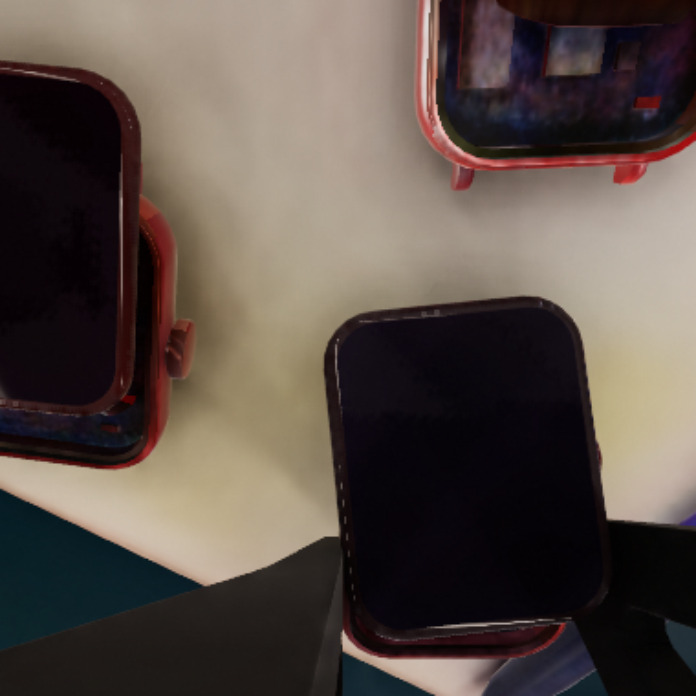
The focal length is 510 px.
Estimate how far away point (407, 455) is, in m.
0.06
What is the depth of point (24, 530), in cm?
10.5
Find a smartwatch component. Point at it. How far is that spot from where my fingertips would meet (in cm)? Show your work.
Where the fingertips would meet: pixel (452, 568), depth: about 8.0 cm
Smartwatch component: pixel (435, 438), depth: about 6.2 cm
Ahead = object depth - fingertip depth = 6.2 - 8.0 = -1.8 cm
Right of the fingertips: about -0.6 cm
Down from the fingertips: about -2.4 cm
Straight-line distance = sqrt(ahead^2 + right^2 + down^2) = sqrt((-1.8)^2 + (-0.6)^2 + (-2.4)^2) = 3.1 cm
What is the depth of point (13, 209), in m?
0.06
